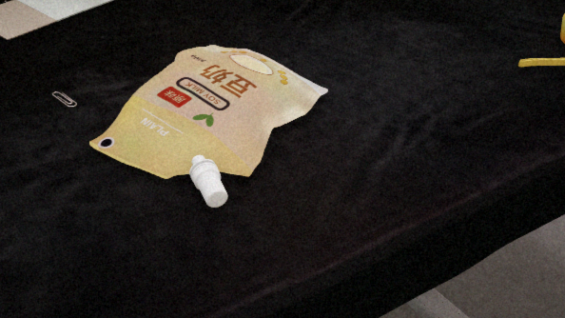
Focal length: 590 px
Which is nearer in depth, pixel 52,201 or the pale yellow spout pouch located at 207,119? -> pixel 52,201
Which is nearer in depth, pixel 242,167 or pixel 141,74? -> pixel 242,167
Which is nearer in depth, pixel 96,307 or pixel 418,189? -> pixel 96,307
Which is nearer in depth, pixel 429,297 or pixel 422,82? -> pixel 422,82
How far apart, point to point, are the pale yellow spout pouch located at 207,119 and pixel 242,167? -> 6 cm
